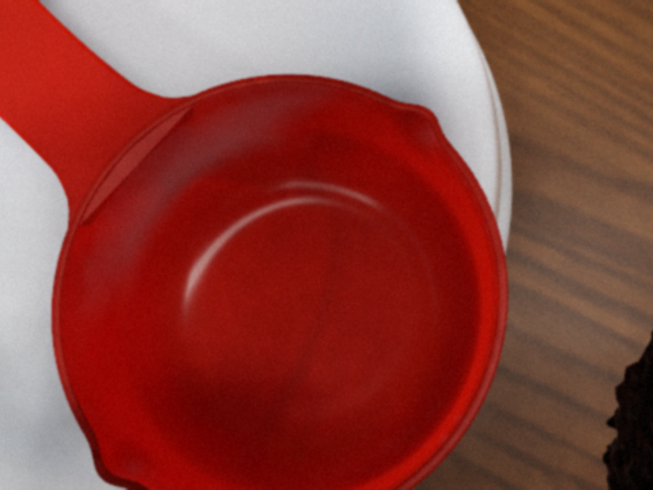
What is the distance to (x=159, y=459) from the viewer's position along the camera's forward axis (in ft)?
0.322

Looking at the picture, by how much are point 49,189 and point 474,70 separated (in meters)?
0.085

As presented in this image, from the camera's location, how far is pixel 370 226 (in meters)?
0.120

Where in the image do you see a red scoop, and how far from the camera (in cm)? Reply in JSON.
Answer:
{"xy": [245, 342], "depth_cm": 11.9}

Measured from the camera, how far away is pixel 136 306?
115mm

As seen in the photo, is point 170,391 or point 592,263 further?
point 592,263

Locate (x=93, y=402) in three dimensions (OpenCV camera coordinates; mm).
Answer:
(-33, 22, 95)

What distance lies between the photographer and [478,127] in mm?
125

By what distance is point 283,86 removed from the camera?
9.9 cm

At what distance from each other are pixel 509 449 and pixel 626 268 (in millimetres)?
53

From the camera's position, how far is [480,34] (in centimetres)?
16.8

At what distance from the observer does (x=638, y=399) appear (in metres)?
0.075

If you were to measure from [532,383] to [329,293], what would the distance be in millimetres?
67

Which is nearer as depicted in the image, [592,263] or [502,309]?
[502,309]

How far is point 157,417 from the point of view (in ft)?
0.357

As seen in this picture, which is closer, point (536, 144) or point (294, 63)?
point (294, 63)

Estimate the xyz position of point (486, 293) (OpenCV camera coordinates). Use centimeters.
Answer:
(2.4, 0.7, 9.6)

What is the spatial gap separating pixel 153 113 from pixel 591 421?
4.79 inches
